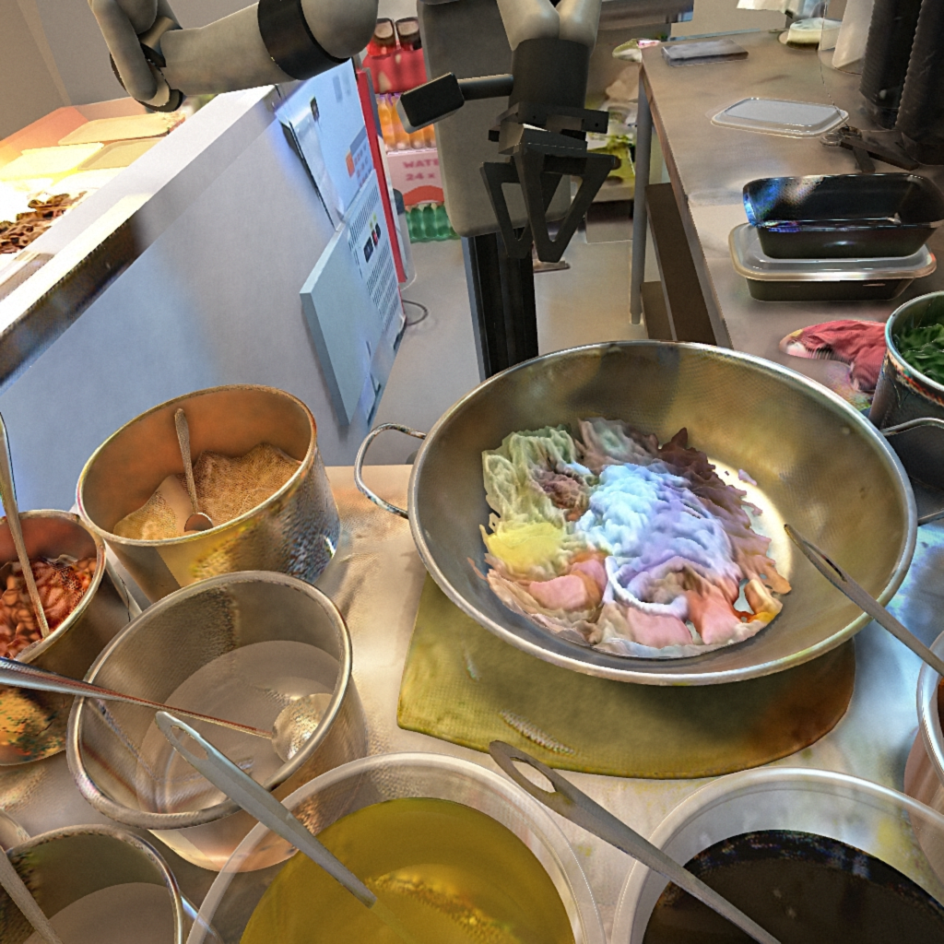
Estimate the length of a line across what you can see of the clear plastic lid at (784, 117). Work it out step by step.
True span ≈ 19.6 cm
Endpoints: (723, 110), (840, 124)
Span in pixels = √((840 − 723)² + (124 − 110)²) = 118 px
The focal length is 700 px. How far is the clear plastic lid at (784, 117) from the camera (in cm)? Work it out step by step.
Depth = focal length × true span ÷ span in pixels = 700 × 19.6 ÷ 118 = 116.3 cm
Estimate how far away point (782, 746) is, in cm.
42.6
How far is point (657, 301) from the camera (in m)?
2.014
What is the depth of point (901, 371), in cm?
54.5
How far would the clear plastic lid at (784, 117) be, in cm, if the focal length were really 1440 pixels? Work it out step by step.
Depth = focal length × true span ÷ span in pixels = 1440 × 19.6 ÷ 118 = 239.2 cm
